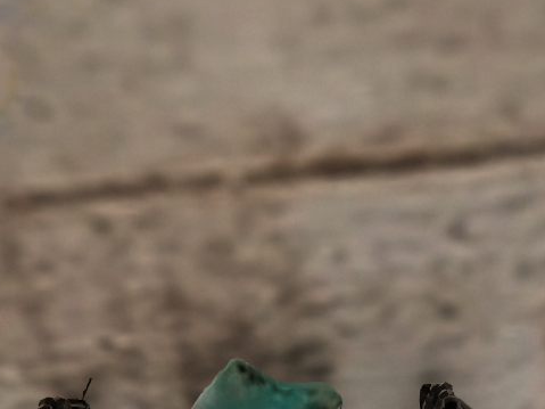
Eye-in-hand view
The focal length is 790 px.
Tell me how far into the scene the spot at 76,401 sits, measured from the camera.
9.2cm
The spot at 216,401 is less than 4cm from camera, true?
No
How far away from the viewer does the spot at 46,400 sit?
8.4cm
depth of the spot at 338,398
9.0cm
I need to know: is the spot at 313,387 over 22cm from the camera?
No
